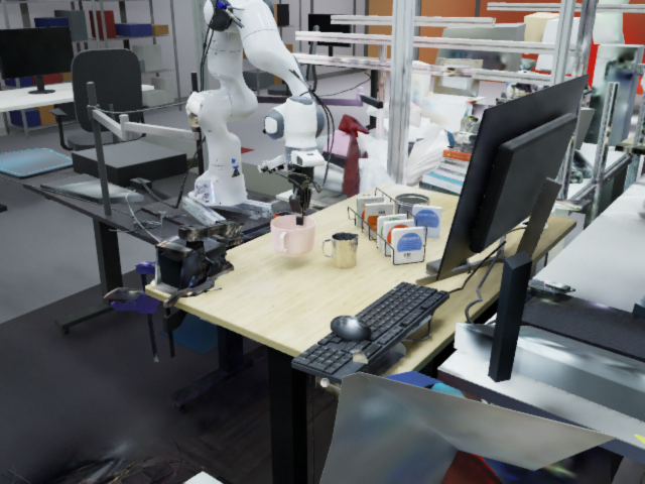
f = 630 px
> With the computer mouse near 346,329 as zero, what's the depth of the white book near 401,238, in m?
0.49 metres.
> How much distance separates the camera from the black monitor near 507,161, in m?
1.44 metres.
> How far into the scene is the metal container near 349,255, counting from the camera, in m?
1.74 metres.
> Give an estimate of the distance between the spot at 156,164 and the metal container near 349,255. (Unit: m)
1.27 metres.
